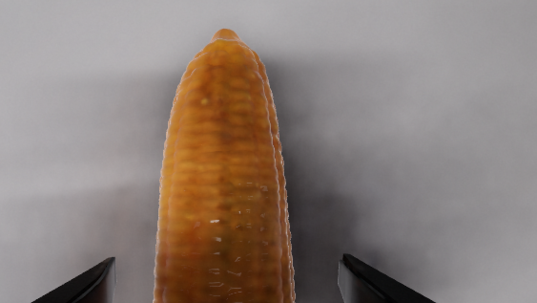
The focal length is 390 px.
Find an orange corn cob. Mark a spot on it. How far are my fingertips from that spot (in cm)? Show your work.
Where the fingertips would meet: pixel (229, 271), depth ≈ 13.3 cm
Orange corn cob: pixel (198, 256), depth ≈ 11.5 cm
Forward = object depth − fingertip depth = 11.5 − 13.3 = -1.8 cm
Right of the fingertips ≈ -0.9 cm
Down from the fingertips ≈ -0.9 cm
Distance = √(forward² + right² + down²) = √((-1.8)² + (-0.9)² + (-0.9)²) = 2.2 cm
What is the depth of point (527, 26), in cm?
16.8
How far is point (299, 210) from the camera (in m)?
0.16
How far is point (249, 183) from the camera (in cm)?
12.0
